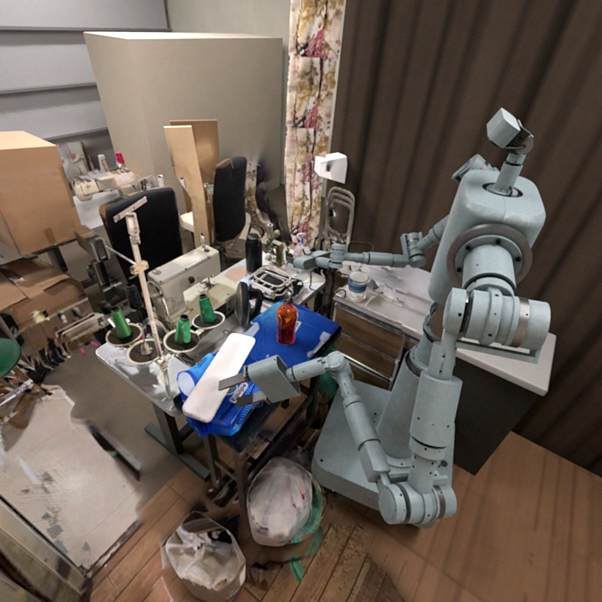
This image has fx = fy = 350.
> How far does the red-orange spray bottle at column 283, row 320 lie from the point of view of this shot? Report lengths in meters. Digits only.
1.32
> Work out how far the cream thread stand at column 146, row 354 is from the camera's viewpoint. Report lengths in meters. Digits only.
1.20
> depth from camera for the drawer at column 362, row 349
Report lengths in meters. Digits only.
1.80
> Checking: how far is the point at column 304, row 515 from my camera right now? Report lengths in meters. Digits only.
1.45
